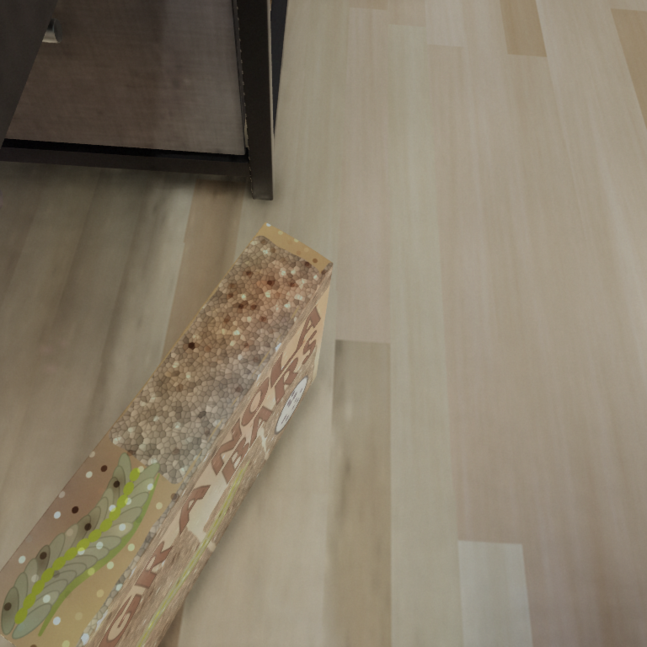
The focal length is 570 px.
Q1. Tell me the distance between point 153,547 and point 52,118. In cm, please. Round it.
A1. 27 centimetres.

Q2. Tell me the distance between point 142,635 and point 264,146. In cm, please. Round it.
A2. 27 centimetres.

Q3. Tell me the distance between point 264,285 and point 9,72. In cm, please. Round it.
A3. 13 centimetres.

Q4. distance from camera to point 48,155 (cm)? Round it.
A4. 37 centimetres.

Q5. What's the distance to point 264,146 from the camera position (cm)? Round it.
A5. 35 centimetres.

Q6. From where this photo was taken, how far away is point 52,118 (cm)? Round it.
A6. 34 centimetres.

Q7. Which object has the greater depth, point 153,547 or point 142,635?
A7. Point 142,635.

Q8. How do point 264,285 and point 9,72 compare, which is closer to the camera?
A8. Point 9,72.

